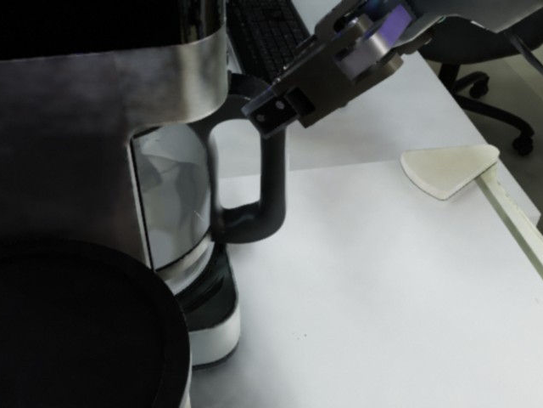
Of the point at [429, 246] and the point at [391, 398], the one in front from the camera's view is the point at [391, 398].
Looking at the point at [204, 391] and the point at [126, 97], what sits nearer the lens is the point at [126, 97].
Looking through the camera, the point at [496, 320] is about 51.7 centimetres away.
The camera's distance to the point at [364, 298] comes out to 53.3 centimetres.
Between the point at [429, 246] and the point at [391, 398], the distance is 17.1 centimetres.
The distance from the camera to the point at [21, 317] is 31.1 centimetres.
The Euclidean distance from the point at [364, 298] to the point at [126, 97] measures 30.2 centimetres.
